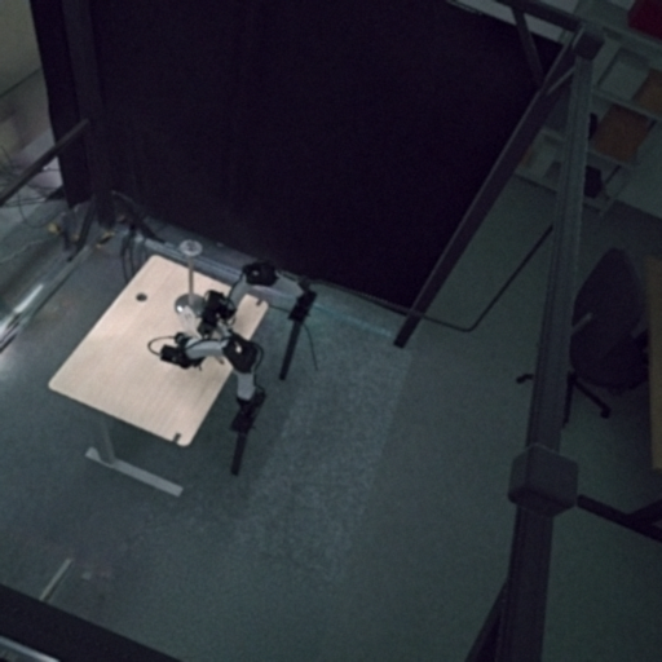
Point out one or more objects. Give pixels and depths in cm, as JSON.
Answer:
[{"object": "utensil stand", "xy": [184, 299], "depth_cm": 247.4}]

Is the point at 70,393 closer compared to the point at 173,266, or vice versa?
the point at 70,393

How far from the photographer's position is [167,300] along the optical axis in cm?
246.8

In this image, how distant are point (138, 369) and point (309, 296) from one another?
801mm

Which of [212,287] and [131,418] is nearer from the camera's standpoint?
[131,418]

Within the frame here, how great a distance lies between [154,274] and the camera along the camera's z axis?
2.534 meters

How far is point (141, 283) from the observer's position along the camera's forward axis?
248.9 centimetres

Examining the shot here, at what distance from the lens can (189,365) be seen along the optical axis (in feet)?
6.675

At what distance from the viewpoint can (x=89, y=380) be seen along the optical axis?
2.170 meters

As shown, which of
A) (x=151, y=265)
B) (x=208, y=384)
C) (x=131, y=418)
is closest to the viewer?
(x=131, y=418)

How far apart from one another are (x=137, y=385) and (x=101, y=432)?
1.042ft

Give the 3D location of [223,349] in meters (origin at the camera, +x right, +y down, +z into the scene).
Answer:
(-0.372, 0.065, 1.870)

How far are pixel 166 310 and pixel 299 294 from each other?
60.1 centimetres

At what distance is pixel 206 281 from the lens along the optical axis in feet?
8.457

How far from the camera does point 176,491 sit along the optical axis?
2633 millimetres

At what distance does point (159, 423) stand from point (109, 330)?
0.493m

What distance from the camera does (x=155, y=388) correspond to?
87.09 inches

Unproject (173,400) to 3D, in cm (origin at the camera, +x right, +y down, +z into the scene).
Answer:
(-63.7, 28.0, 220.0)
